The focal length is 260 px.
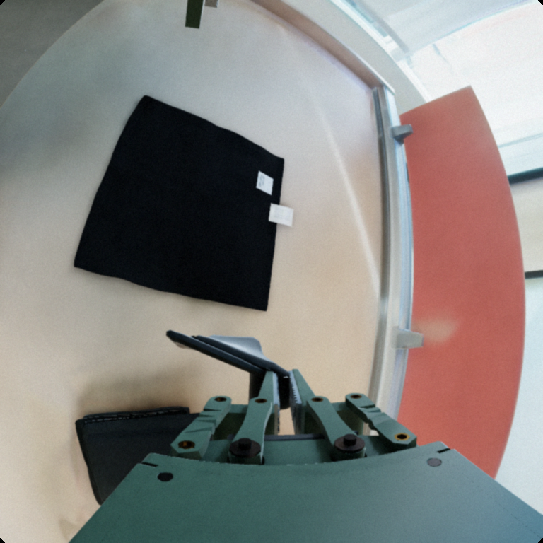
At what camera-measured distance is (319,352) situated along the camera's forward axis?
526 millimetres

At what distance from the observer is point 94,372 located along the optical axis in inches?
11.33

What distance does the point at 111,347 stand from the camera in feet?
1.010

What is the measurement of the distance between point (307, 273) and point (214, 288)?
0.202m

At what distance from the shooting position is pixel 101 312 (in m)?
0.306

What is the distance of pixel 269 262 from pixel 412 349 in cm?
44.8

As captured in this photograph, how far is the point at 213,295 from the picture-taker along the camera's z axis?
402mm

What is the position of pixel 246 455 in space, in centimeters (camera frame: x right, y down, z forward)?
(-0.8, 5.7, 6.7)

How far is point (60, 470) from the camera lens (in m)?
0.219

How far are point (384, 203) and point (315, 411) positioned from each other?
749 mm

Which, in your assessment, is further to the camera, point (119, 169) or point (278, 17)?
point (278, 17)

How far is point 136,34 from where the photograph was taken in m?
0.335

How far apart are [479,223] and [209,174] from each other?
2.064 feet

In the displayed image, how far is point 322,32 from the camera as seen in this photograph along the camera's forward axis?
2.076ft

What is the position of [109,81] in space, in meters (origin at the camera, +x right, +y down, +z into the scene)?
(-0.286, -0.335, 0.314)

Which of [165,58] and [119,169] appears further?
[165,58]

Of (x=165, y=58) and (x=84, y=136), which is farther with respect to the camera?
(x=165, y=58)
